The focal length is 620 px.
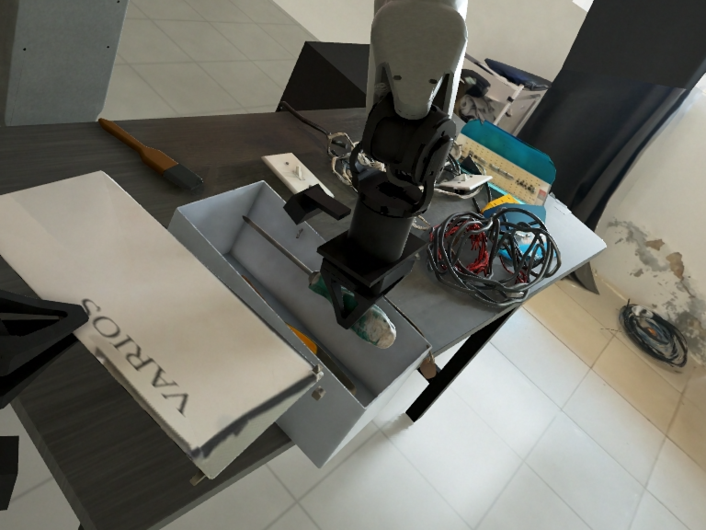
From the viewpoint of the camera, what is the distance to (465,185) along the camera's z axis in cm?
122.7

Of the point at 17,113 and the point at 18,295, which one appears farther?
the point at 17,113

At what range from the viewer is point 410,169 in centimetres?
51.3

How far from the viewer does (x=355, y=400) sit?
0.586 meters

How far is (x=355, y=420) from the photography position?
0.593 metres

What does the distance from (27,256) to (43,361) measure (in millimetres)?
92

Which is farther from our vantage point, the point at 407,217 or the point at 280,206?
the point at 280,206

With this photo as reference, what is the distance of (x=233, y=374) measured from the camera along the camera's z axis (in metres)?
0.482

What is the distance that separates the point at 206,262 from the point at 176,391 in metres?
0.224

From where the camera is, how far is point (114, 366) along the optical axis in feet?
1.440

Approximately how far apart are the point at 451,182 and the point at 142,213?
2.628 feet

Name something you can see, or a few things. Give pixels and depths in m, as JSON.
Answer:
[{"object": "wire coil", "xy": [483, 243], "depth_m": 1.070}, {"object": "wide brush", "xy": [171, 173], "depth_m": 0.872}, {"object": "black cable coil", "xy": [505, 287], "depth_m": 1.029}]

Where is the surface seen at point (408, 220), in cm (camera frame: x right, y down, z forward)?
(5.1, -4.1, 57.0)

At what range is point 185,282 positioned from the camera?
0.530m

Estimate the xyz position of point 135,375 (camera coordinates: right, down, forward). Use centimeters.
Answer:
(-15.6, 7.9, 44.2)

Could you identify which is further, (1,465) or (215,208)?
(215,208)

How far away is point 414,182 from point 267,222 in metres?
0.279

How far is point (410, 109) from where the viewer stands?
0.500m
